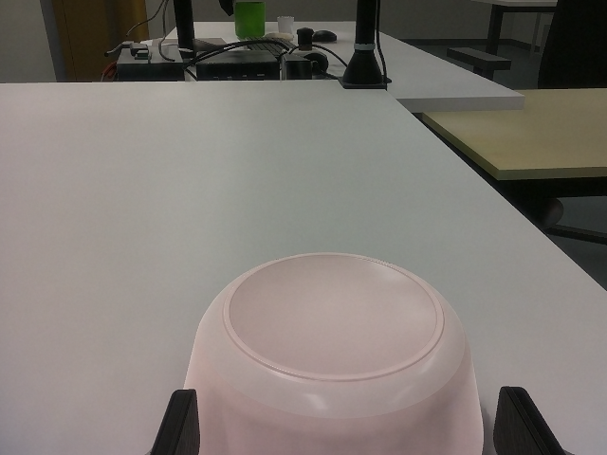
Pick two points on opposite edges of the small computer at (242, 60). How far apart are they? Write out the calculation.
Real size ≈ 15.0 cm
Endpoints: (189, 61), (279, 60)
Apparent size = √((279 - 189)² + (61 - 60)²) = 90 px
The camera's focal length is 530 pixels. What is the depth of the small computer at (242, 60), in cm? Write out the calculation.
Depth = focal length · real size / apparent size = 530 · 15.0 / 90 = 88.3 cm
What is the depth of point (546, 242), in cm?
34.2
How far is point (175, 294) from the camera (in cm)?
28.5
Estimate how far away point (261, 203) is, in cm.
39.6
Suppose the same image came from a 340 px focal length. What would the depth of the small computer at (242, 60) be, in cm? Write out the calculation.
Depth = focal length · real size / apparent size = 340 · 15.0 / 90 = 56.7 cm
